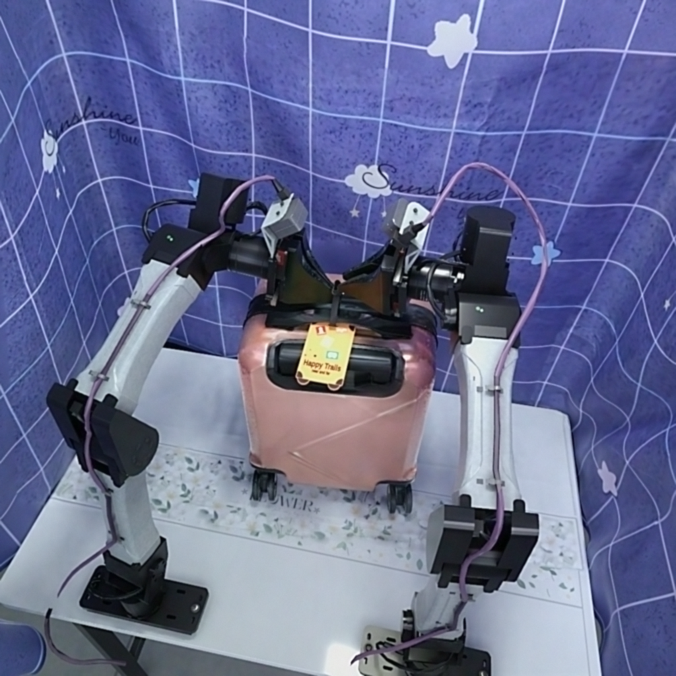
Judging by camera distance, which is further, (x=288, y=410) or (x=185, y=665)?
(x=185, y=665)

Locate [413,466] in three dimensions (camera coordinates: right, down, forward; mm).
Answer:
(132, 225, 987)

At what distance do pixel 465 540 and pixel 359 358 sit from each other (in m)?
0.315

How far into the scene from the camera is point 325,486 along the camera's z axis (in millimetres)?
1033

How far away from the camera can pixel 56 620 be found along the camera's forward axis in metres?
1.601

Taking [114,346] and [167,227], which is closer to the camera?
[114,346]

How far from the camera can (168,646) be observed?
1.562 metres

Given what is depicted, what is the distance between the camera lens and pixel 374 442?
0.918m

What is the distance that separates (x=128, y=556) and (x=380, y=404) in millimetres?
420

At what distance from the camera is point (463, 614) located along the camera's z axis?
0.692 meters

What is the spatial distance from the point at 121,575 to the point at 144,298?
0.447 metres

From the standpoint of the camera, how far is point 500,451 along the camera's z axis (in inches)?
22.21

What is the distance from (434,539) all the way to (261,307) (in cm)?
43.6

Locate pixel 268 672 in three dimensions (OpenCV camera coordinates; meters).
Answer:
(-0.188, 0.904, 1.524)

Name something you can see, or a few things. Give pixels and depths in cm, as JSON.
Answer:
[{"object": "luggage tag", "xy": [333, 346], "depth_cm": 79.9}]

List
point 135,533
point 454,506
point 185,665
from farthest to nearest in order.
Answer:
point 185,665
point 135,533
point 454,506

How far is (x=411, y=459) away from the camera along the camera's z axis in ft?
3.145

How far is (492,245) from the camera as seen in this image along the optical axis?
63.1 cm
